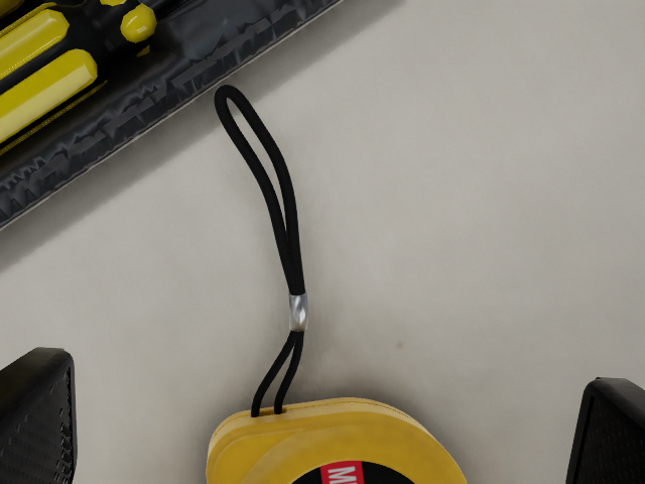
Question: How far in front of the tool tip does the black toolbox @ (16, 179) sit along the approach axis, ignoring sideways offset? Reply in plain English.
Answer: The fingertips would draw even with the black toolbox after a forward move of 5 centimetres.

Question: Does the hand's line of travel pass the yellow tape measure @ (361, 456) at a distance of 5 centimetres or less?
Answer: yes

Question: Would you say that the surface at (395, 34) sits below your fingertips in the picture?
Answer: No.

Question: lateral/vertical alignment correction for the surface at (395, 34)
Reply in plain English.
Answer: Lining up the fingers on the surface at (395, 34) means moving them 2 centimetres right and 5 centimetres up.

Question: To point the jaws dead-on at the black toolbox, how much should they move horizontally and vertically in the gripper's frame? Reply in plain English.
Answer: Getting the TCP in line with the black toolbox takes 6 centimetres left and 2 centimetres up.

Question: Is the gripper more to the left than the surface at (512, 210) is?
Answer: yes

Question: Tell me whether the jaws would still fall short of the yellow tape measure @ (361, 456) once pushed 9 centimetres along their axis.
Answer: no

